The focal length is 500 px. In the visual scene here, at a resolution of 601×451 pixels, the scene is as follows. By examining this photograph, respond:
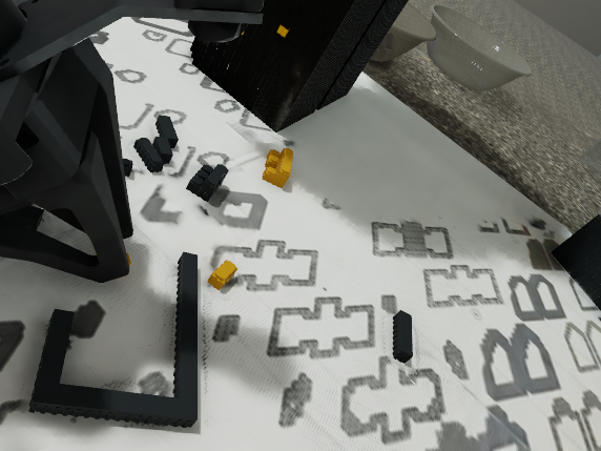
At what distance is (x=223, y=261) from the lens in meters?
0.26

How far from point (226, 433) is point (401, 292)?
0.15 metres

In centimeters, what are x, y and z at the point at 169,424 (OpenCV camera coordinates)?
(-4.9, 7.4, 18.9)

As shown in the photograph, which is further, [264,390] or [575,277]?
[575,277]

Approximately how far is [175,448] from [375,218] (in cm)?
21.8

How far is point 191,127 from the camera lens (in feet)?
1.06

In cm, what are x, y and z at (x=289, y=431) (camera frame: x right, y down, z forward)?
(-0.5, 8.5, 21.4)

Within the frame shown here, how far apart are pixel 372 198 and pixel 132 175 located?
182 millimetres

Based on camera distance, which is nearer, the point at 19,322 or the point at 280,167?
the point at 19,322

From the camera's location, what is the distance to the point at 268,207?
0.31 meters

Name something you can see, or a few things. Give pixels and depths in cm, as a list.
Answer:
- short black block (210,177): 27.7 cm
- translucent grey bowl (467,50): 66.3 cm

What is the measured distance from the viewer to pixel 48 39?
0.422 ft

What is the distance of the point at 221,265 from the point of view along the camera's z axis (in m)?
0.25

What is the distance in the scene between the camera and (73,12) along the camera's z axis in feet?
0.45

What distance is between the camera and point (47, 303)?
0.20 m

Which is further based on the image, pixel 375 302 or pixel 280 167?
pixel 280 167

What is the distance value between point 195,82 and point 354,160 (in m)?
0.14

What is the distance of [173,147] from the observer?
0.980 ft
